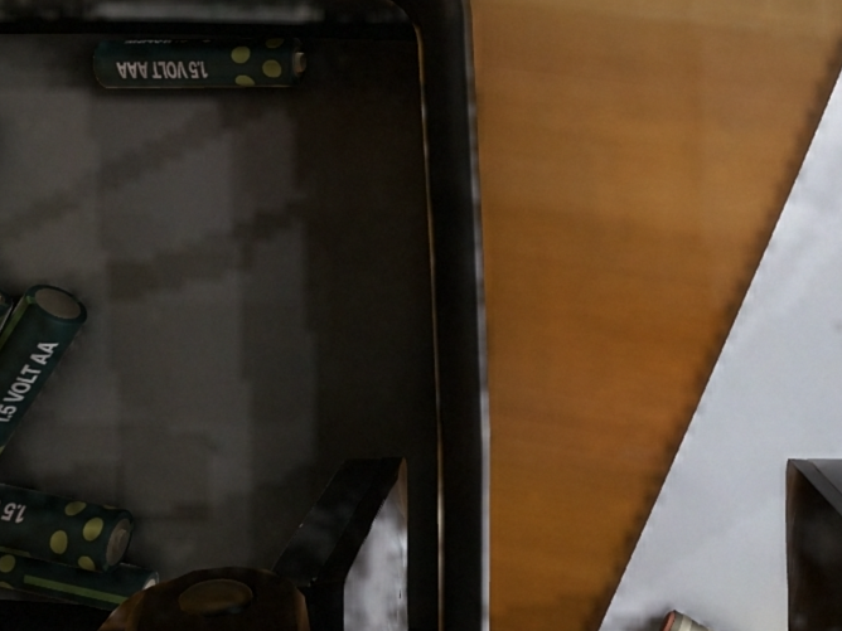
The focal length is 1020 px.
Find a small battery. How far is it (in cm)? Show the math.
Pixel: (243, 69)
Opposite edges: (93, 64), (306, 61)
Size in the image = √((306 − 93)² + (64 − 61)²) = 213 px
Real size ≈ 4.5 cm
Distance from the camera = focal length × real size ÷ size in the image = 1020 × 4.5 ÷ 213 = 21.5 cm
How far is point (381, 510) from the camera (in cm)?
9.5
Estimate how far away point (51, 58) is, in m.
0.228
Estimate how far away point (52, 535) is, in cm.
22.8
